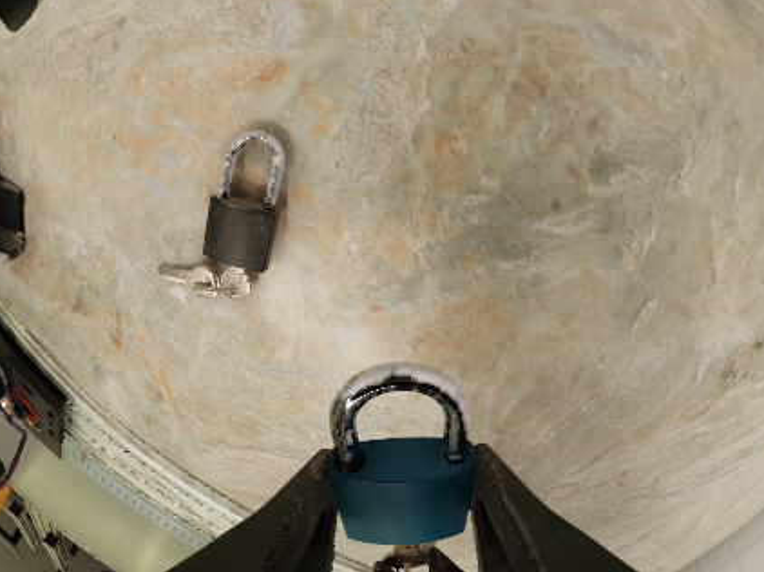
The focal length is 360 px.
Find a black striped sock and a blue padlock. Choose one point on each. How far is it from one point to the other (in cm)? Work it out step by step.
Black striped sock: pixel (11, 243), depth ≈ 13.6 cm
Blue padlock: pixel (397, 509), depth ≈ 8.5 cm
Difference in the image plane ≈ 28.5 cm
Depth difference = 13.6 − 8.5 = 5.1 cm
Total distance = √(difference in the image plane² + depth difference²) = √(28.5² + 5.1²) = 29.0 cm
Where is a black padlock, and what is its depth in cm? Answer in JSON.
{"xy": [243, 227], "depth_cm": 13.6}
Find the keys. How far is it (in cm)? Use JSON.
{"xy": [229, 279], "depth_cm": 15.3}
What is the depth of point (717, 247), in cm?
14.3
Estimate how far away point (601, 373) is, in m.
0.18
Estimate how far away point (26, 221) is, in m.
0.14
